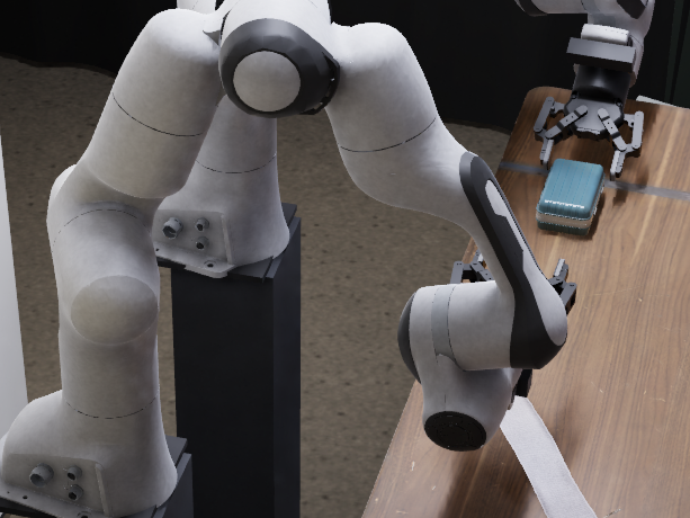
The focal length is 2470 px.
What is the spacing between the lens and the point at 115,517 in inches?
111.30

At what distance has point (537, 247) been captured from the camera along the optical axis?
10.739 ft

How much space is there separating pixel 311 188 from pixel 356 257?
24.3 centimetres

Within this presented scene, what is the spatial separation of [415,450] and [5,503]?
1.606 ft

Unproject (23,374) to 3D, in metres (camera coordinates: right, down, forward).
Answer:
(-0.524, 0.188, 4.017)

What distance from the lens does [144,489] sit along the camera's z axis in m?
2.832

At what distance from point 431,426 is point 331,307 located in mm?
1888

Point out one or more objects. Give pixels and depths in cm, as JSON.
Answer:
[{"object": "teal case", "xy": [581, 195], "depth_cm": 328.6}, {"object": "white bandage", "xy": [540, 462], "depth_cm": 292.5}]

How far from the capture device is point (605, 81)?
3364mm

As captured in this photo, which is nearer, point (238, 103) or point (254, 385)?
point (238, 103)

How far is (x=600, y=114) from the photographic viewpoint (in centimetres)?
335.9

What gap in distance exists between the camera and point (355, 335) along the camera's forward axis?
451.4 centimetres

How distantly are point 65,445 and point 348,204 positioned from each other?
2093mm

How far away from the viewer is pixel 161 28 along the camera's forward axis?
252.5 cm

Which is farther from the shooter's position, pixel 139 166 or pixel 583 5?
pixel 583 5

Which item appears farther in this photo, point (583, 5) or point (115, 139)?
point (583, 5)

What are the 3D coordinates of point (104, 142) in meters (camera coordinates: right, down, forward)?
(-0.252, -0.122, 2.584)

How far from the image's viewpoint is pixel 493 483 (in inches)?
114.02
